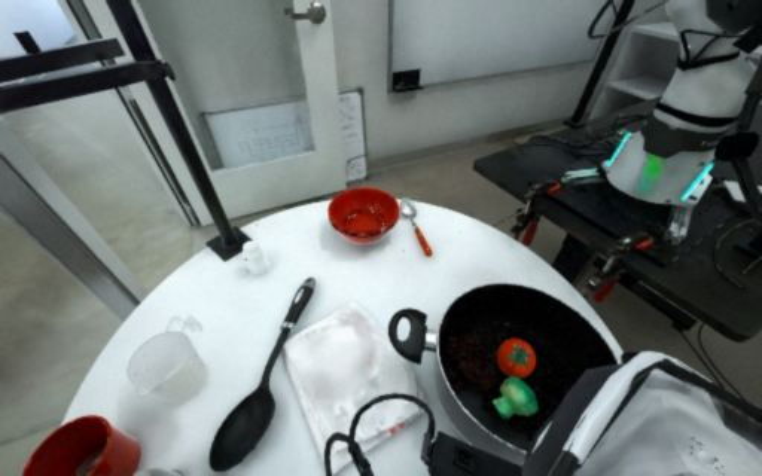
Quick one: is the red bowl at column 360, row 203 under 10 cm wide? Answer yes or no.
Answer: no
how far away is the black serving spoon at column 237, row 427 from the camera in this shot
Answer: 45.1 cm
